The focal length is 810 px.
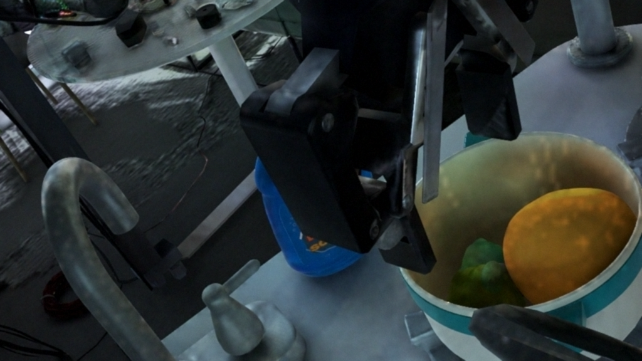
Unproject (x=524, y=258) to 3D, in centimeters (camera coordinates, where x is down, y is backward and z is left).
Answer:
(3.7, -38.7, -9.7)

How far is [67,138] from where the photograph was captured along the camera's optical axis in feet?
7.078

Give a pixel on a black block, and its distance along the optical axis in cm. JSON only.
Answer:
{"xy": [135, 25], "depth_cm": 205.1}

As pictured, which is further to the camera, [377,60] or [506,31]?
[506,31]

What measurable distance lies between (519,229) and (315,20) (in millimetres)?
194

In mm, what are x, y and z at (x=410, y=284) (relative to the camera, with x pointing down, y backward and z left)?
(50, -392, -43)

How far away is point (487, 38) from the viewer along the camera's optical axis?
0.940 feet

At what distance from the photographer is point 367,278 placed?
52.6 centimetres

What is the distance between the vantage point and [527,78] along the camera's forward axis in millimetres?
617

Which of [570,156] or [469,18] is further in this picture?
[570,156]

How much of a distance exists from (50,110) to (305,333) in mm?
1760

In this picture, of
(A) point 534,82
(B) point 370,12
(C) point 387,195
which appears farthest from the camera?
(A) point 534,82

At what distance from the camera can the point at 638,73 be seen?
574mm

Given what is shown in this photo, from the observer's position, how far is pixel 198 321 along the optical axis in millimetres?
555

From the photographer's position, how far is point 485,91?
12.79 inches

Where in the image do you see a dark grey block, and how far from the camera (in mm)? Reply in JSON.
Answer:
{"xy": [78, 52], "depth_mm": 2082}

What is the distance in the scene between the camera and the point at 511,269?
396 mm

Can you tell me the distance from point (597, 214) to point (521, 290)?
0.182 ft

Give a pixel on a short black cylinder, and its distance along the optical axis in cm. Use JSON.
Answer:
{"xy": [207, 12], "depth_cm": 194.7}

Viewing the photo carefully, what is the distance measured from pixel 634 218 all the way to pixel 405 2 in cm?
19.8
